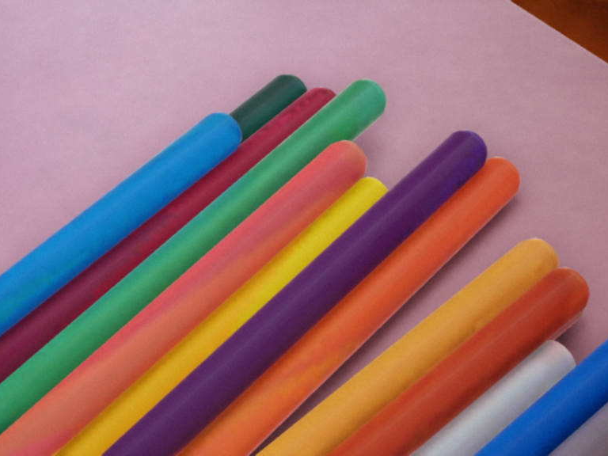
- viewer distance to the purple marker at pixel x=317, y=302: 38.6 cm
- depth of pixel x=41, y=256: 40.1 cm
- distance between pixel x=273, y=147 and the purple marker at pixel x=317, y=302: 5.9 cm
- pixel x=241, y=282 distance from viewpoint: 39.7 cm
